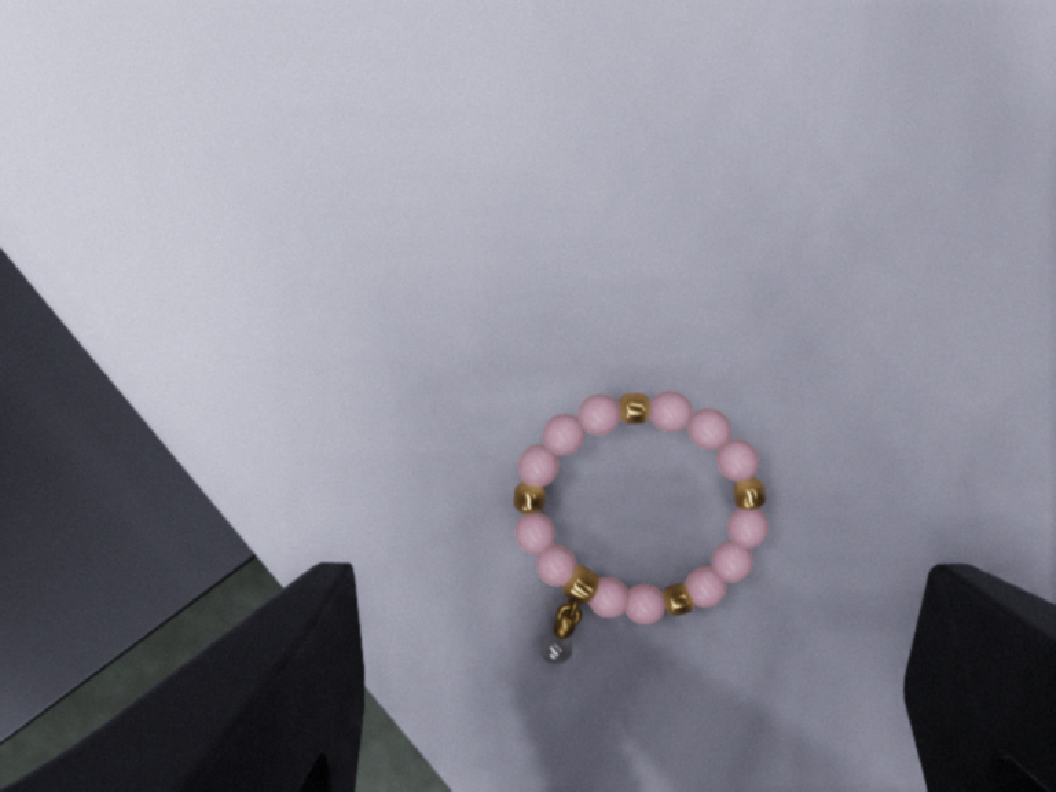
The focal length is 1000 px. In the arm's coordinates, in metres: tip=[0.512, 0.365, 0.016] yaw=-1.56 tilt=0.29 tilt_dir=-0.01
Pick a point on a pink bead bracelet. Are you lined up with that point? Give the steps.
Pink bead bracelet: at (638, 406)
Going straight down, the gripper lands at: (611, 528)
Error right in the picture ≈ 0.002 m
Error up in the picture ≈ 0.014 m
Picture right, in the arm's axes = (cos(yaw), sin(yaw)) = (cos(-1.56), sin(-1.56)) = (0.011, -1.000)
Picture up, in the arm's axes = (-sin(yaw), cos(yaw)) = (1.000, 0.011)
Move = error right × picture right + error up × picture up = 0.002 × (0.011, -1.000) + 0.014 × (1.000, 0.011) = (0.014, -0.002) m
Goal = tip + move = (0.512, 0.365) + (0.014, -0.002) = (0.526, 0.363) m
Length of the move = √(0.014² + (-0.002)²) = 0.014 m
Lined up (within 0.02 m)? 0.014 < 0.02, so yes
